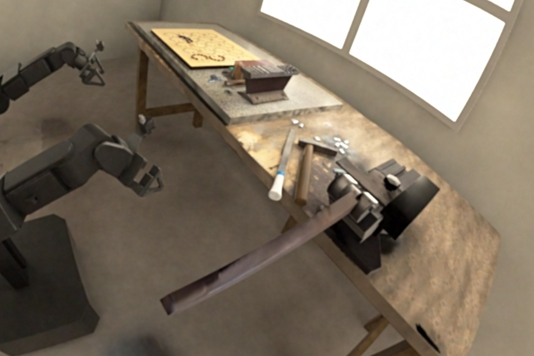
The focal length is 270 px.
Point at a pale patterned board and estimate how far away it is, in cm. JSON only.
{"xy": [209, 41], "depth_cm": 136.7}
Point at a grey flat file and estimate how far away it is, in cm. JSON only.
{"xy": [284, 158], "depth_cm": 76.9}
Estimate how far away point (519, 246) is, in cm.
78.4
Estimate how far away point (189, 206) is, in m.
1.750
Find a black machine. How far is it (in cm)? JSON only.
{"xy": [405, 197], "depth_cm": 56.7}
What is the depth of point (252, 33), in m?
1.892
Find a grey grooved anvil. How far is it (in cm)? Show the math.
Location: (256, 82)
Edges: (267, 65), (269, 102)
Apparent span = sqrt((269 - 267)^2 + (102 - 65)^2) = 37 px
Physical span ≈ 13.6 cm
Depth = focal length * physical span / apparent span = 270 * 13.6 / 37 = 99.2 cm
